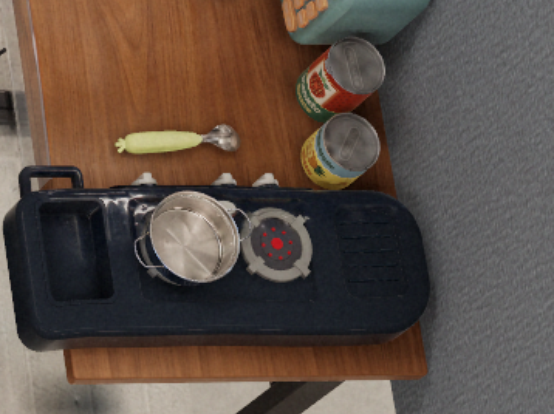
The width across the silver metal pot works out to 0.10 metres.
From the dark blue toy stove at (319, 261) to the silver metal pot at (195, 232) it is 0.14 metres.
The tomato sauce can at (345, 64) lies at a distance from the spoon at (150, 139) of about 0.23 metres.
